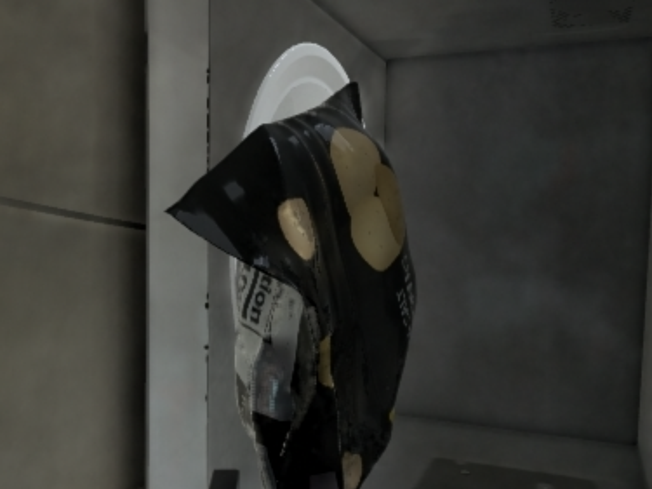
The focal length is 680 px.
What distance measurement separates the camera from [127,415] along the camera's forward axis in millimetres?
380

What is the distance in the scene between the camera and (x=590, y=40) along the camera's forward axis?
605 millimetres

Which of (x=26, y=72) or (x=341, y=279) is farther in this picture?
(x=26, y=72)

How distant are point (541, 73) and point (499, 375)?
0.274 metres

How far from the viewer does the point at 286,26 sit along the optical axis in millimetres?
440

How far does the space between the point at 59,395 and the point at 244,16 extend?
0.228 m

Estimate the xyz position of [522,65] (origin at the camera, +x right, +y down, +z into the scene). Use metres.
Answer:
(0.174, -0.159, 0.626)

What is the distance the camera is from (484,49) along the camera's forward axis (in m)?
0.633

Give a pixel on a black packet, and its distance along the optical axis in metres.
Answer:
(339, 232), 0.201 metres

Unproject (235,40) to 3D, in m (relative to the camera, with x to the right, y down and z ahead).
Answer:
(-0.050, -0.111, 0.376)

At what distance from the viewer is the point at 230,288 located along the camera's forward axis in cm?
37.7

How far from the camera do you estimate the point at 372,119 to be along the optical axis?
63.1cm

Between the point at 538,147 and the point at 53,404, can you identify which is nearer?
the point at 53,404

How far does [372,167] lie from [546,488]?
1.206ft

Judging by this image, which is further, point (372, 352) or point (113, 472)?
point (113, 472)

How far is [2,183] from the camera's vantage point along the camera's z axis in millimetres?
291

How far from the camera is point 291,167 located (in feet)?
0.578

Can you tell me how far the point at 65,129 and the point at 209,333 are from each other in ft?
0.411
